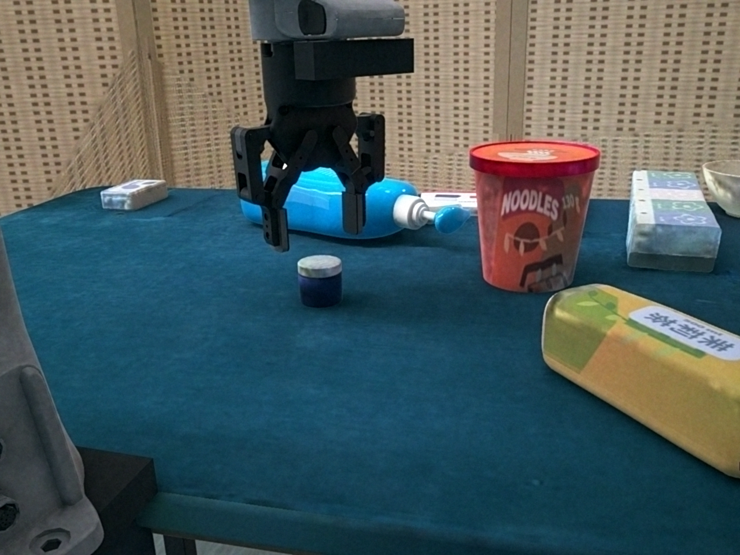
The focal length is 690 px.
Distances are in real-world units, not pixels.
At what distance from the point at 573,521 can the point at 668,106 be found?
49.95 inches

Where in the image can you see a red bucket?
[541, 261]

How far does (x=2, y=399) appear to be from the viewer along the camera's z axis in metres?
0.29

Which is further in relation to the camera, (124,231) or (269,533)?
(124,231)

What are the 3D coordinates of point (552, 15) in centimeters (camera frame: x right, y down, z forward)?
(37.9, -54.4, 144.5)

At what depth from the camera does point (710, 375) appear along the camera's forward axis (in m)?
0.37

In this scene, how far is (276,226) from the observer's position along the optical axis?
22.49 inches

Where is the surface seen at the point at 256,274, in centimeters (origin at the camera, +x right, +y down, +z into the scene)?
(-11.4, -0.3, 70.0)

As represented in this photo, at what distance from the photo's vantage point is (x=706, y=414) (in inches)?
14.59

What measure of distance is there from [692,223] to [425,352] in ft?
1.07

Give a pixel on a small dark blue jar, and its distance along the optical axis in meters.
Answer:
[314,296], 0.609 meters

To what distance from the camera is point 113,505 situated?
33.7cm

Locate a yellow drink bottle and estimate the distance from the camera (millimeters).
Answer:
[649,355], 400 millimeters

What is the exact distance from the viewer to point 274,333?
0.56 meters

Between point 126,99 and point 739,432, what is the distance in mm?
1298

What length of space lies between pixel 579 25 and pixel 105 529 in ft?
4.55

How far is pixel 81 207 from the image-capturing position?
3.242 feet

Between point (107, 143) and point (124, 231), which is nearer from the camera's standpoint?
point (124, 231)

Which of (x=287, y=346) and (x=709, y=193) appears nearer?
(x=287, y=346)

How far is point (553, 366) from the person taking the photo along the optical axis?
0.48 meters
